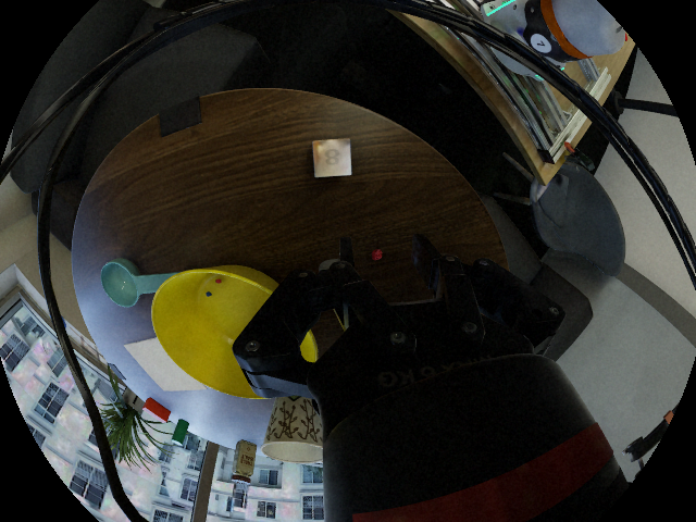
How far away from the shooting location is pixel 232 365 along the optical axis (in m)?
0.265

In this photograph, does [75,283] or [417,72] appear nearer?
[75,283]

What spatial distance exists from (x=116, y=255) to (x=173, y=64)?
886 millimetres

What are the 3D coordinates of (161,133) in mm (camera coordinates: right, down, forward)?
(-180, -123, 170)

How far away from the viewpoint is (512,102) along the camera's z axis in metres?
0.352

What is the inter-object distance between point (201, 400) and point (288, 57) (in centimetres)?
136.4

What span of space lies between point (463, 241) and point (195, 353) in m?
0.333

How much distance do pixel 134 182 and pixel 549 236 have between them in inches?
56.65

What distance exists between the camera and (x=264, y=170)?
0.203 metres

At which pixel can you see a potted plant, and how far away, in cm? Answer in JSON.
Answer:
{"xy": [132, 406], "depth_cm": 52.6}

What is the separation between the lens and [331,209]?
22.4 centimetres

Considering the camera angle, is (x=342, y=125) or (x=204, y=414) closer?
(x=342, y=125)

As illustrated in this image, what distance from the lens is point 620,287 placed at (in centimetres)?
85.8

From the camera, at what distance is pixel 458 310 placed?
0.083m

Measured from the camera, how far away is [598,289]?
3.310 feet

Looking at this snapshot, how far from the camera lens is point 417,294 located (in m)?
0.275

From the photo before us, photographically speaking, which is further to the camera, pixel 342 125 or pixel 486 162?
pixel 486 162

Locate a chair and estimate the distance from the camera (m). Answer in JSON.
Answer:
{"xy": [563, 221], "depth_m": 0.887}

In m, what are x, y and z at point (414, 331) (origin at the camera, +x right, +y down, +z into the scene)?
(0.024, 0.025, 0.084)

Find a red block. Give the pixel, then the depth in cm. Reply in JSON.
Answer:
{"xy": [164, 412], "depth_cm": 37.3}
